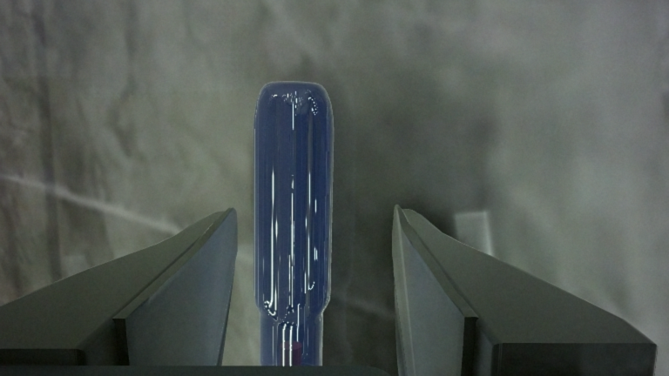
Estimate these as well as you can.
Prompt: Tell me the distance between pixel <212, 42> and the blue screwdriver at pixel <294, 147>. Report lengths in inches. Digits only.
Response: 1.8

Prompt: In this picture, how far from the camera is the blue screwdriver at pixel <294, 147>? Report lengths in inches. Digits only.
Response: 5.5

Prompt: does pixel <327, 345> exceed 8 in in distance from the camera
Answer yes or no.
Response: No

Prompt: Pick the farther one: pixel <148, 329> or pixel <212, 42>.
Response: pixel <212, 42>

